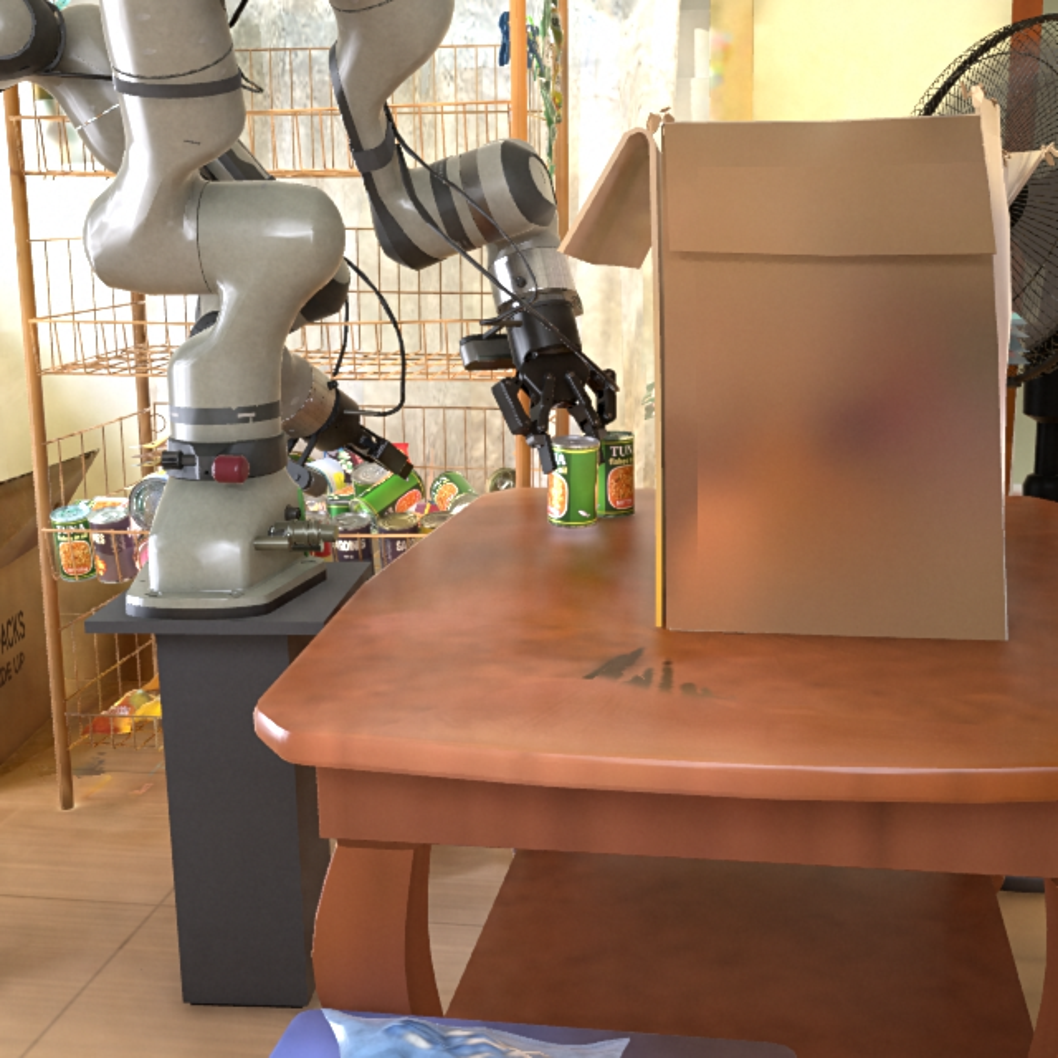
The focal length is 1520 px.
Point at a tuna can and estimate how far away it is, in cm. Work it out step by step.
Pixel: (579, 473)
Endpoints: (572, 528), (574, 434)
Apparent span = √((574 − 572)² + (528 − 434)²) = 94 px
Actual span ≈ 10.3 cm
Depth = focal length × actual span ÷ apparent span = 1520 × 10.3 ÷ 94 = 166.6 cm
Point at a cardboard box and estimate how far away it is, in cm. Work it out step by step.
Pixel: (901, 250)
Endpoints: (794, 633), (810, 120)
Apparent span = √((810 − 794)² + (633 − 120)²) = 513 px
Actual span ≈ 39.2 cm
Depth = focal length × actual span ÷ apparent span = 1520 × 39.2 ÷ 513 = 116.1 cm
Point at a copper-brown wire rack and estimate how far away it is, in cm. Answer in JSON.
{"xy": [17, 209], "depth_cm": 190.7}
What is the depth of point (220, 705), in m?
1.484
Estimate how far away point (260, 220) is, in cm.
143.4
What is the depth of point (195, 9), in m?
1.304
